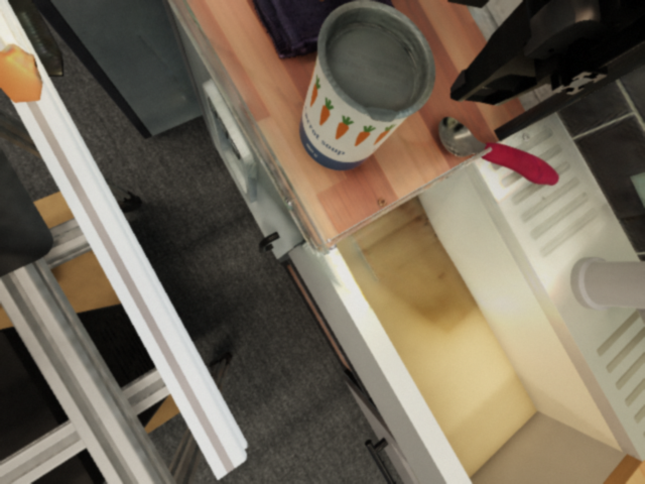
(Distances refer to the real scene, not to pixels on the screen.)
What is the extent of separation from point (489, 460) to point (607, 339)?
190 mm

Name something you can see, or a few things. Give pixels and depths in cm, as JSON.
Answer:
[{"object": "spoon", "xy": [510, 159], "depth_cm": 23.6}, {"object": "soup can", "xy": [343, 144], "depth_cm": 17.3}]

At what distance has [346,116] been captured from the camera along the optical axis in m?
0.146

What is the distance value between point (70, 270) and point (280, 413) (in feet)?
1.759

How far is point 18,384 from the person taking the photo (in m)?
0.223

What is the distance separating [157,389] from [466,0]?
29.4cm

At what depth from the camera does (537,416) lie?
338 millimetres

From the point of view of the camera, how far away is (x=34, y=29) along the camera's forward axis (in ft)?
0.638

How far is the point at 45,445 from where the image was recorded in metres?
0.171

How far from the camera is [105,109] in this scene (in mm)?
662

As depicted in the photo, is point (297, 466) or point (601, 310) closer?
point (601, 310)

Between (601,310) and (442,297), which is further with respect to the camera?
(442,297)

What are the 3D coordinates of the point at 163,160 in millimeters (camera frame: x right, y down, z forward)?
(-392, -200, 679)

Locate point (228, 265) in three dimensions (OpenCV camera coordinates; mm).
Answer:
(-235, 59, 685)

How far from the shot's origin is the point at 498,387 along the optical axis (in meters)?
0.337

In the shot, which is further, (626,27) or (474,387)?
(474,387)

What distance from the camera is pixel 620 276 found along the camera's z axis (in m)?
0.225

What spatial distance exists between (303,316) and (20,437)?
532 millimetres
